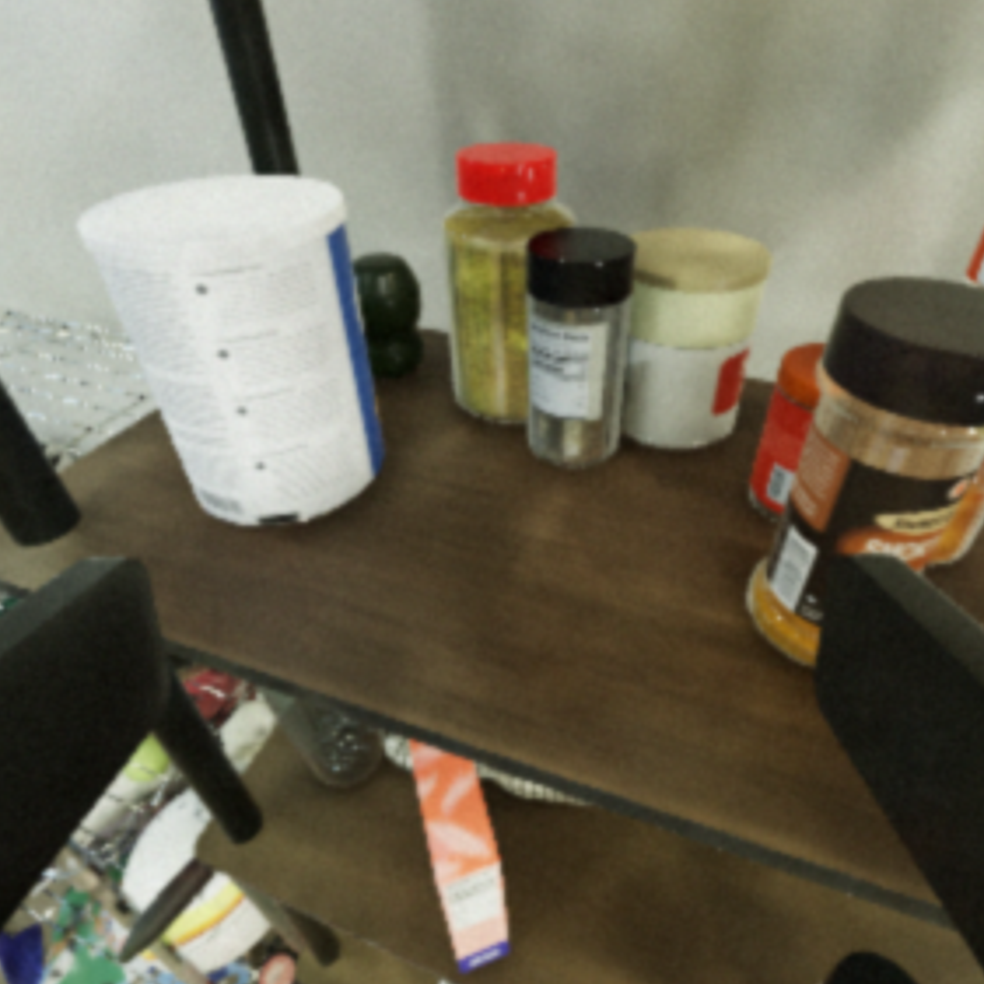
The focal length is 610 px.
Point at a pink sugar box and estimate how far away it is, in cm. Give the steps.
Pixel: (470, 887)
Opposite edges: (431, 857), (497, 844)
Apparent span = √((497 - 431)² + (857 - 844)²) = 67 px
True span ≈ 3.8 cm
Depth = focal length × true span / apparent span = 610 × 3.8 / 67 = 34.6 cm
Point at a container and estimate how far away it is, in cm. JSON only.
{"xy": [236, 344], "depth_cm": 24.2}
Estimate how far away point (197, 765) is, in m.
0.42
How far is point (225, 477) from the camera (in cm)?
28.1
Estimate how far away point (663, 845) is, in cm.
49.4
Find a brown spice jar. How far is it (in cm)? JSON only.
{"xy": [887, 470], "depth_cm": 18.1}
